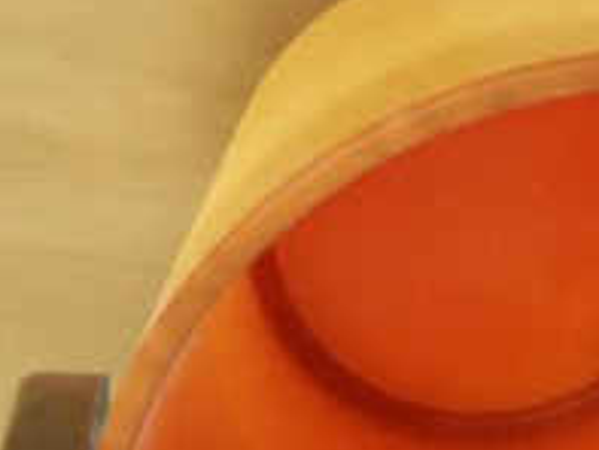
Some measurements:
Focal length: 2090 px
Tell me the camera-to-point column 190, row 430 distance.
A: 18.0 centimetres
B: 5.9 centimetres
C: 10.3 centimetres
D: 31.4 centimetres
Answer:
A
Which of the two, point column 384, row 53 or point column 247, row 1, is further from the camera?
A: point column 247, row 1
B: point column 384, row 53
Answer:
A
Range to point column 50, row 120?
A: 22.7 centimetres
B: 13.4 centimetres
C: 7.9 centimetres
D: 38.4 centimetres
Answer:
A
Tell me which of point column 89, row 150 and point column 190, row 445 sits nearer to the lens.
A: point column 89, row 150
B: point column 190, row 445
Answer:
B
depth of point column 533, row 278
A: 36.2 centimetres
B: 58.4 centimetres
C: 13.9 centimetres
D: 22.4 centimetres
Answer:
D
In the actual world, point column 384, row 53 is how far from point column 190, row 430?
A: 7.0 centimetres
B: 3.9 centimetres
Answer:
B
